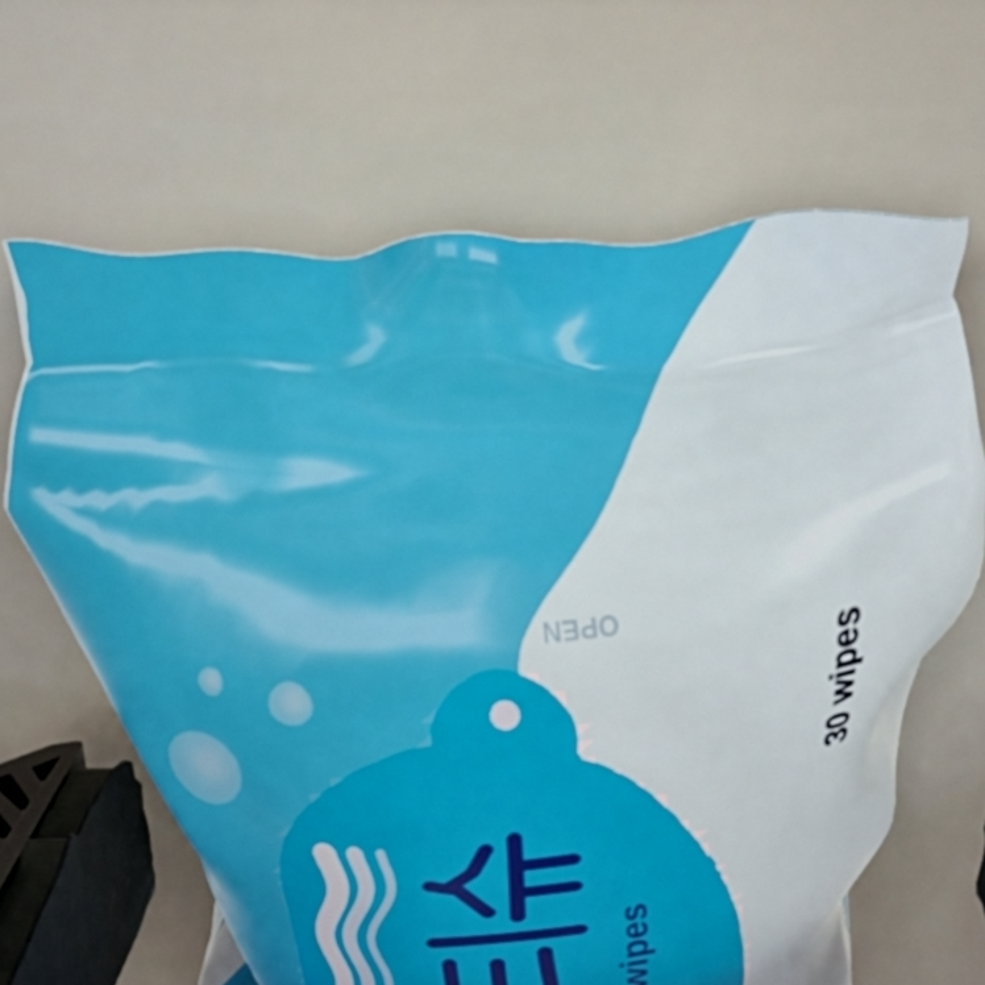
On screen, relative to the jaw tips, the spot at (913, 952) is lower.
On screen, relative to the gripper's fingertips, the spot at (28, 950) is lower.
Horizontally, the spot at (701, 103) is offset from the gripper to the right.
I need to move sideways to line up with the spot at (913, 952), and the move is 2 inches right.
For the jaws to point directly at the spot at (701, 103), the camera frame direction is up.
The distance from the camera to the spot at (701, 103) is 5 inches.
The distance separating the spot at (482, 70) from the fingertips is 3 inches.
